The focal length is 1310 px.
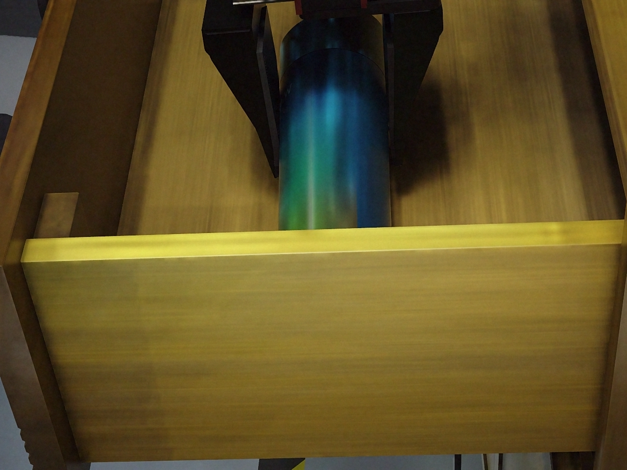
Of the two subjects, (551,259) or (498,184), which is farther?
(498,184)

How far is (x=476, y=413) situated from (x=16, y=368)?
17.5 cm

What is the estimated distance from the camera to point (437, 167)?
0.639 meters

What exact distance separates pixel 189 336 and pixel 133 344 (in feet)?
0.071

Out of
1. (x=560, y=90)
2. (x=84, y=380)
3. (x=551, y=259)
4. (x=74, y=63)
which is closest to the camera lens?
(x=551, y=259)

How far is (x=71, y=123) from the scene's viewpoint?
1.765 feet

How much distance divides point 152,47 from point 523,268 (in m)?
0.338

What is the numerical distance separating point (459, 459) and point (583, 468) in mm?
87

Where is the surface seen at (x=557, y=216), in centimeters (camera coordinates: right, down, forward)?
(11.3, -0.9, 60.8)

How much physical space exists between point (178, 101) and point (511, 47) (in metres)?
0.182

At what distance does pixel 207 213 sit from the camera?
0.626m

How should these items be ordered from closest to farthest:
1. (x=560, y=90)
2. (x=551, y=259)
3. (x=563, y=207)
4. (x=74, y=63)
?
(x=551, y=259), (x=74, y=63), (x=563, y=207), (x=560, y=90)

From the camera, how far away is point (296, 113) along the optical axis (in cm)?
59.6

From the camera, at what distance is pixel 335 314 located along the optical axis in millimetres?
472

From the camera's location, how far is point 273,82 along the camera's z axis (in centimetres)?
60.5

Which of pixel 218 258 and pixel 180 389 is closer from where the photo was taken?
pixel 218 258

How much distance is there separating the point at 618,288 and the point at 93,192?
0.788 ft

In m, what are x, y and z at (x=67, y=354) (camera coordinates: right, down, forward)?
(-0.092, 0.045, 0.490)

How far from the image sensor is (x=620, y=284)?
1.444 ft

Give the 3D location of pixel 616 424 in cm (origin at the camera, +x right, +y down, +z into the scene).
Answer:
(11.2, 7.0, 48.3)

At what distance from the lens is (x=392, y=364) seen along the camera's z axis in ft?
1.606

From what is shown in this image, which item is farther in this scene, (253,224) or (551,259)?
(253,224)

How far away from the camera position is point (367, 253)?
0.451 meters
